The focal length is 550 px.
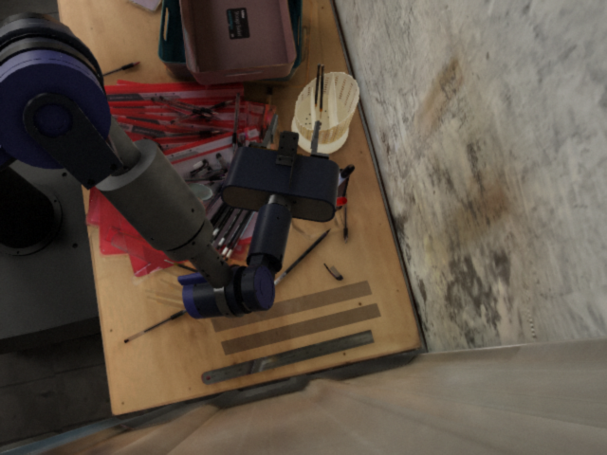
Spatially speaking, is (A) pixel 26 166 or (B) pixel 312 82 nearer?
(B) pixel 312 82

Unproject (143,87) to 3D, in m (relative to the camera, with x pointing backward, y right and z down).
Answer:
(-1.134, -0.329, -0.288)

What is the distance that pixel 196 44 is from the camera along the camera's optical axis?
43.04 inches

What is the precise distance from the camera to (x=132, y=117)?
1.113m

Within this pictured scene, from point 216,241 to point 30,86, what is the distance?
0.724 meters

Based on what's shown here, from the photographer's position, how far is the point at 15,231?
126.4cm

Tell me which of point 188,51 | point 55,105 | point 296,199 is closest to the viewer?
point 55,105

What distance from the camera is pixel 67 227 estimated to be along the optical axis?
1406 mm

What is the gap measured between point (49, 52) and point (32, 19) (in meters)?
0.083

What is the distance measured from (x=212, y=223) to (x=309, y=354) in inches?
12.13

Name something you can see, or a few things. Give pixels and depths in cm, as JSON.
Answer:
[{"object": "flat red sheet", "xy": [162, 118], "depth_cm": 111.6}, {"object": "gel pen", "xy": [134, 337], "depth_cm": 100.5}, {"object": "flat brown strip", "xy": [261, 336], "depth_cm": 102.4}]

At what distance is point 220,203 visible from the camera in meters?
1.080

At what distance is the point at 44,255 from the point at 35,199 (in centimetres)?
16.8

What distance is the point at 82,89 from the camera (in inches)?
14.22

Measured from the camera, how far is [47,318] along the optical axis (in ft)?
4.413

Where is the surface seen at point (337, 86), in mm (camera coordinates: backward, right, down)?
(-1069, 65, -273)

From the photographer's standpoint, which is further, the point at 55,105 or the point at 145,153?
the point at 145,153

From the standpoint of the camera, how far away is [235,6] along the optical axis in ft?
3.676
